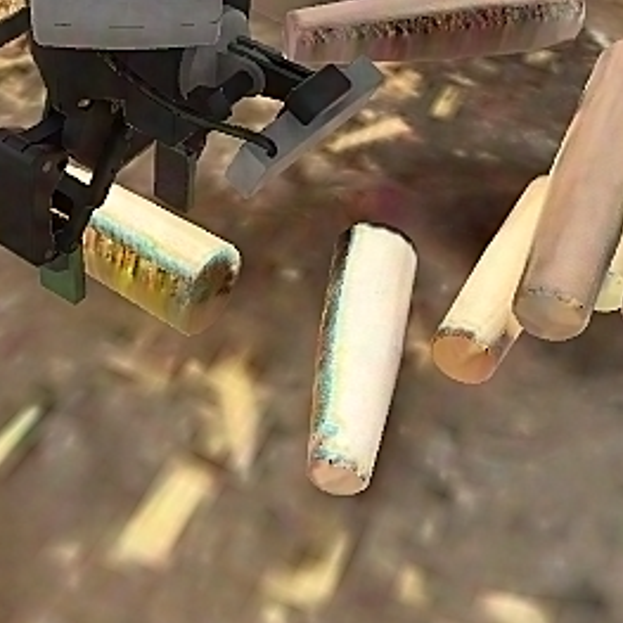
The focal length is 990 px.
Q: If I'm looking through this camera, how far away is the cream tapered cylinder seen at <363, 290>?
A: 19.1 inches
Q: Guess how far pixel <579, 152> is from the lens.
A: 20.8 inches
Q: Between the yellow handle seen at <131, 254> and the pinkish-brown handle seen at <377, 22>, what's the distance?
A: 10.7 inches
